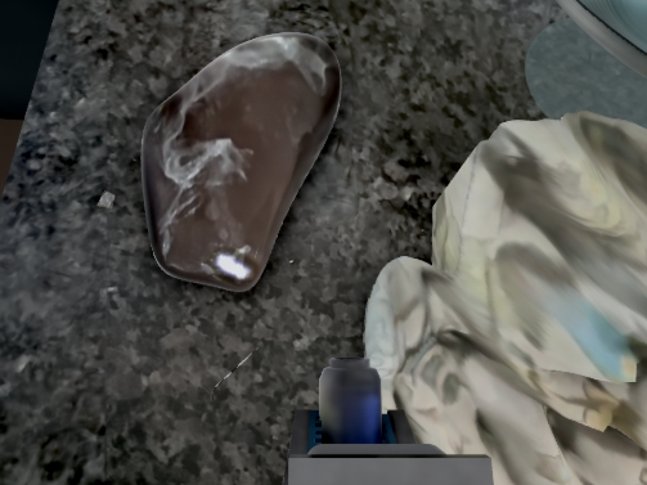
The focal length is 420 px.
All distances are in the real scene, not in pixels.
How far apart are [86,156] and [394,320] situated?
290 millimetres

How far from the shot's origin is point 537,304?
0.234 meters

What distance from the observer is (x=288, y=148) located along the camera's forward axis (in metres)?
0.322

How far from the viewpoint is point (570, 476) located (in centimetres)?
24.7

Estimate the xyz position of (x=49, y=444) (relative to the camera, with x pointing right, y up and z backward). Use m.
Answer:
(-0.192, -0.142, -0.292)

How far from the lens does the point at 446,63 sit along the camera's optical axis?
389mm

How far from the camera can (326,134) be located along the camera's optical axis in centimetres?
34.4

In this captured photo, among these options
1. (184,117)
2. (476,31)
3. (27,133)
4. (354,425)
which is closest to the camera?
(354,425)

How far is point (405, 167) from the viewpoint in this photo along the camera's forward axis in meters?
0.357

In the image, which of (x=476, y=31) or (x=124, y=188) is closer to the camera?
(x=124, y=188)

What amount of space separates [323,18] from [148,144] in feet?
0.689

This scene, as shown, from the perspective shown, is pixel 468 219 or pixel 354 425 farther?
pixel 468 219

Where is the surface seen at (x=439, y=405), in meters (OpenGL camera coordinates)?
(0.078, -0.111, -0.280)

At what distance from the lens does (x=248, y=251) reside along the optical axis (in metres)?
0.302

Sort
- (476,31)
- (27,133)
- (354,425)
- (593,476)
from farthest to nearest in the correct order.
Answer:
1. (476,31)
2. (27,133)
3. (593,476)
4. (354,425)

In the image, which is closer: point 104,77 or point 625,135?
point 625,135

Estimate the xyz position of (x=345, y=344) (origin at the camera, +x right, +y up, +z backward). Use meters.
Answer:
(0.017, -0.077, -0.314)

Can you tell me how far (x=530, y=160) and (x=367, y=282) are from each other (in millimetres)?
148

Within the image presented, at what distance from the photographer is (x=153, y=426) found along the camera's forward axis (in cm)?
29.6

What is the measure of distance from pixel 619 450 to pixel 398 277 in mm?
168

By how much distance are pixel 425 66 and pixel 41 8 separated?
0.831 metres

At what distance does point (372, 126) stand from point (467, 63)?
0.114 meters

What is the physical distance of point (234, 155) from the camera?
31.7 centimetres
